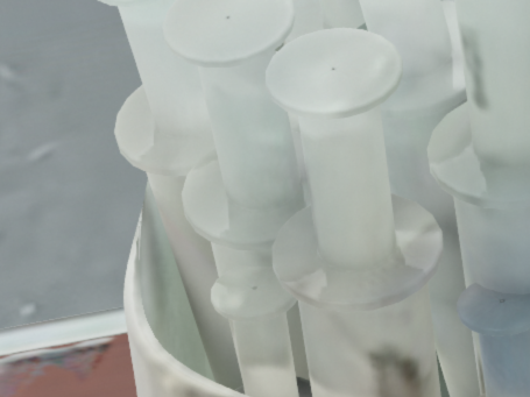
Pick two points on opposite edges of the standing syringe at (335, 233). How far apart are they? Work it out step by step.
Physical size: about 2.4 cm
Edge pixels: (277, 236), (441, 230)
Size in pixels = sqrt((441 - 277)^2 + (236 - 230)^2) = 164 px
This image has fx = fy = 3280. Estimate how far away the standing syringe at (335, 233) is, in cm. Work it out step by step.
Depth = focal length * physical size / size in pixels = 3280 * 2.4 / 164 = 48.0 cm
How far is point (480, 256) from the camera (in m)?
0.486
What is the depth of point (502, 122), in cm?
47.1
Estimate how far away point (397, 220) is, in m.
0.486
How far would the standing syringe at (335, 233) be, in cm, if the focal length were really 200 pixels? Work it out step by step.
Depth = focal length * physical size / size in pixels = 200 * 2.4 / 164 = 2.9 cm
